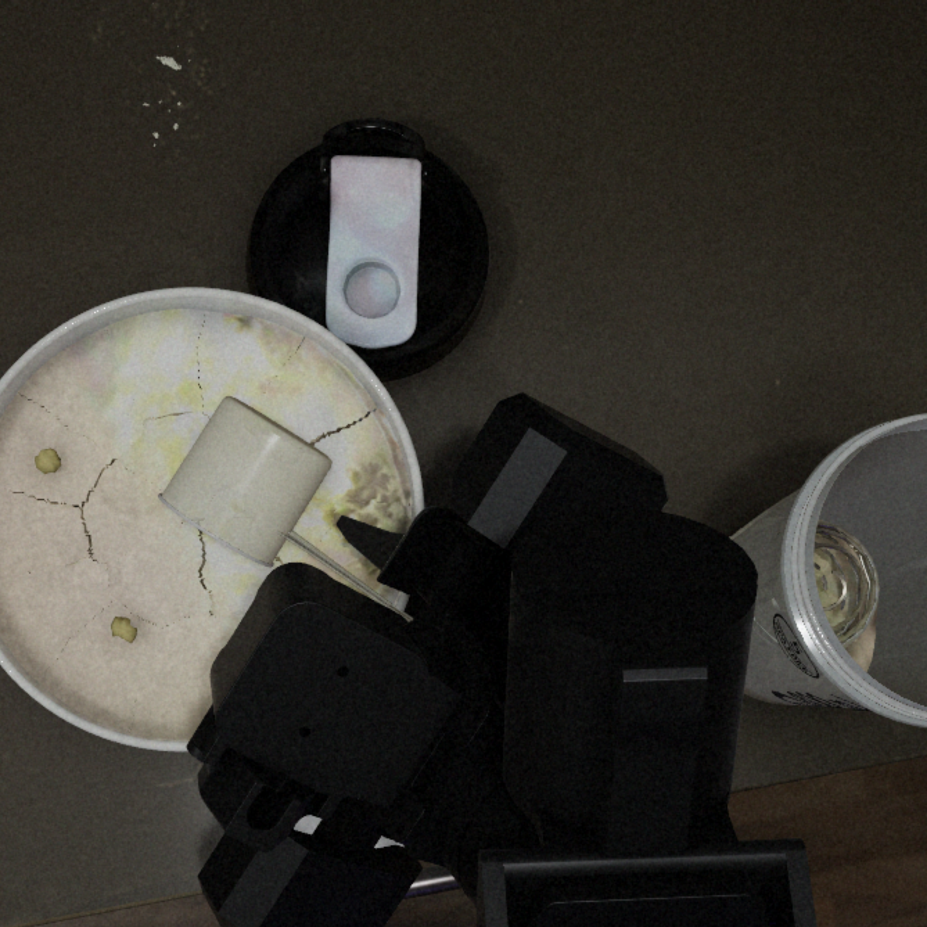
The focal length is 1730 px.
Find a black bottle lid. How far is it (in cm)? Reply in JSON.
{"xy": [403, 243], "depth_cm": 64.3}
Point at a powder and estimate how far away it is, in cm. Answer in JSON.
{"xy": [168, 380], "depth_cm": 62.5}
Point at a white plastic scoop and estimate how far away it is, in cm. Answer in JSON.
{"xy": [240, 462], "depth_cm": 58.7}
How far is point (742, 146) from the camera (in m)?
0.71
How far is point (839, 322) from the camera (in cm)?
69.7
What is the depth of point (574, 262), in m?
0.70
